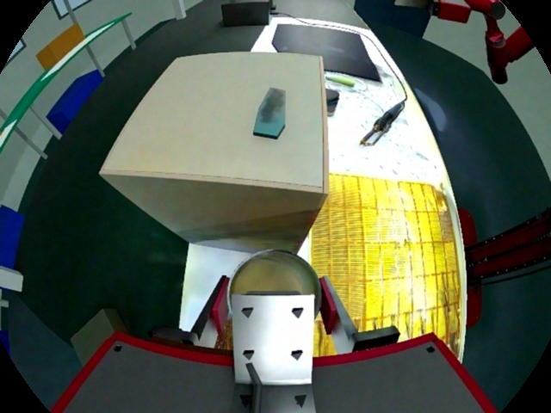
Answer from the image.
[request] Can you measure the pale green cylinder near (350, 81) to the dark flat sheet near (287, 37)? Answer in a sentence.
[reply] The pale green cylinder near (350, 81) and the dark flat sheet near (287, 37) are 301 mm apart.
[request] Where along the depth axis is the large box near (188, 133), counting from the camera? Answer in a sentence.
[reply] Measured from the camera, the large box near (188, 133) is 107 mm away.
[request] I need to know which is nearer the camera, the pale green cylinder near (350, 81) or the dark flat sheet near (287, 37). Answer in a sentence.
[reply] Comparing the pale green cylinder near (350, 81) with the dark flat sheet near (287, 37), the nearer to the camera is the pale green cylinder.
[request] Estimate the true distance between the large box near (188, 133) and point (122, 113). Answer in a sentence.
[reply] The distance of the large box near (188, 133) from point (122, 113) is about 455 mm.
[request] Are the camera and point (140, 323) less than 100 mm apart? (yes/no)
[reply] no
